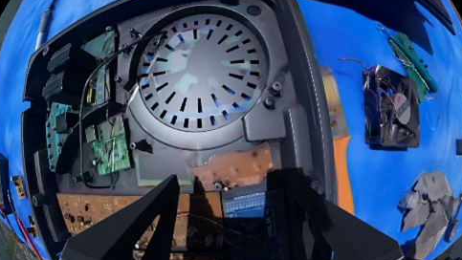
the spot at pixel x=151, y=131 left-right offset from the jaws: left: 7 cm
range to the small green board at x=102, y=139 from gripper tips: 13 cm
fingertips → the black cooling fan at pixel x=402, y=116: 18 cm
which closer to hand, the small brown board at x=249, y=164 or the grey rag at x=425, y=185: the small brown board
tool tip to the spot at pixel x=287, y=179: 5 cm
